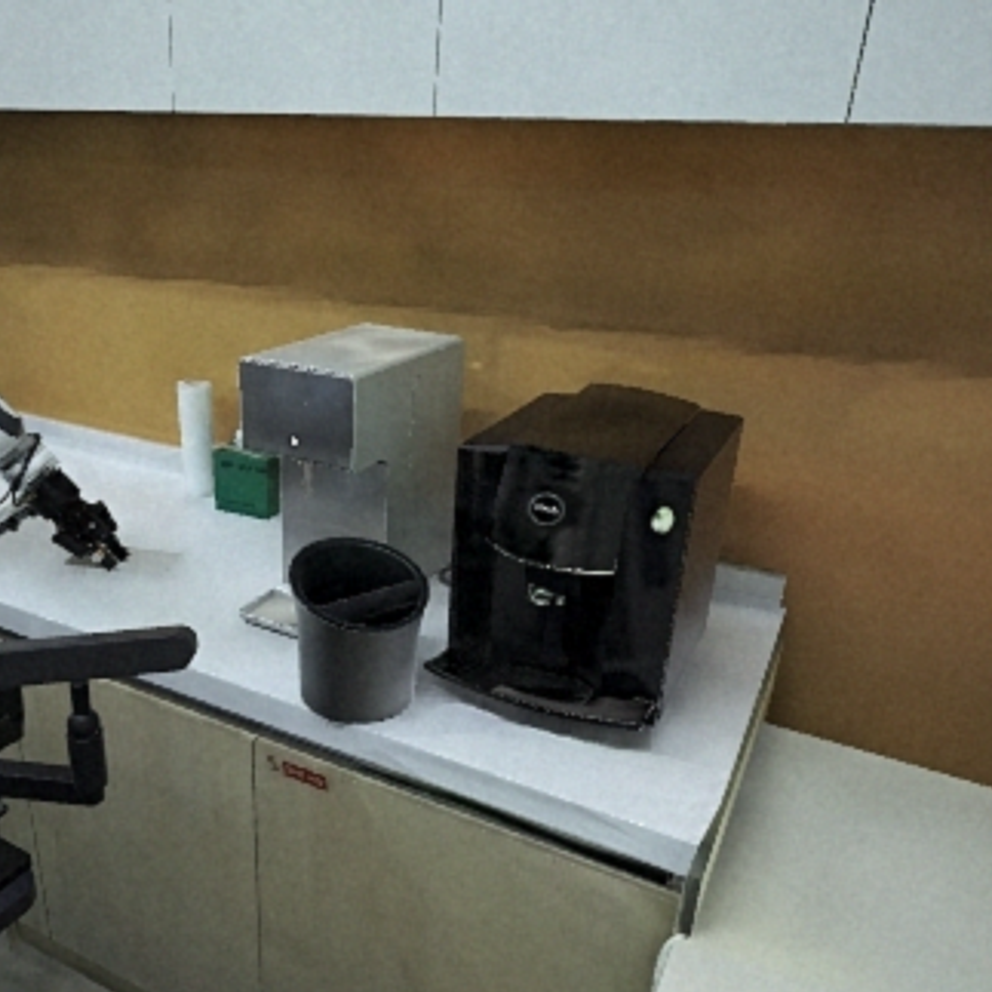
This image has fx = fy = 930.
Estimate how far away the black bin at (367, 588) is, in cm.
115.2
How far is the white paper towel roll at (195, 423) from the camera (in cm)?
178.8
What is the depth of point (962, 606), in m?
1.331
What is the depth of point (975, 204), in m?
1.165
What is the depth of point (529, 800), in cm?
104.0
